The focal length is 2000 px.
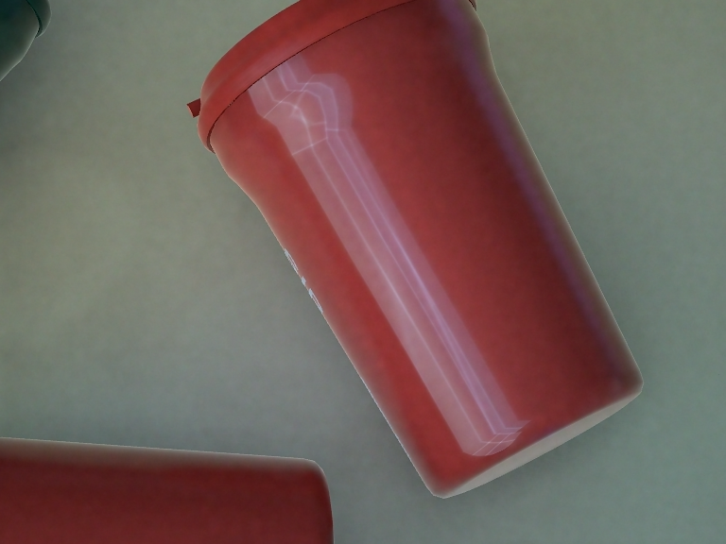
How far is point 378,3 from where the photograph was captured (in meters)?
0.536

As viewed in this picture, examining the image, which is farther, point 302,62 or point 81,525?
point 302,62

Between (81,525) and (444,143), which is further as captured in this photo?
(444,143)

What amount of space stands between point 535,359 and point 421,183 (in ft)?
0.182

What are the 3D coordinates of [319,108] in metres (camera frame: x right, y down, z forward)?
(-0.012, -0.044, 0.535)

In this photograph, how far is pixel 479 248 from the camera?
52.9 centimetres

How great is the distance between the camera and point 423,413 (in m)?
0.535

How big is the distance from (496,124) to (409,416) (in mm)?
83

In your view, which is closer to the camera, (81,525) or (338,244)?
(81,525)

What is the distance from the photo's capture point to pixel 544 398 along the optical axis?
1.716 feet

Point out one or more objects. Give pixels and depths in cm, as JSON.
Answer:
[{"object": "red tumbler", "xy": [447, 195], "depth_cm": 53.1}]

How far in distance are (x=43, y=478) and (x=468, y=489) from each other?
125mm

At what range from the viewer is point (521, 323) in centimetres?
52.7

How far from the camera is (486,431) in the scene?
1.722ft

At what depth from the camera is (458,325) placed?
527 millimetres

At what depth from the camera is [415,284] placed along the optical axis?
0.530 meters

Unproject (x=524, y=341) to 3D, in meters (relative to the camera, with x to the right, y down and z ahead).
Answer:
(0.042, 0.018, 0.526)

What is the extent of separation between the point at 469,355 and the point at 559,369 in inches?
0.94
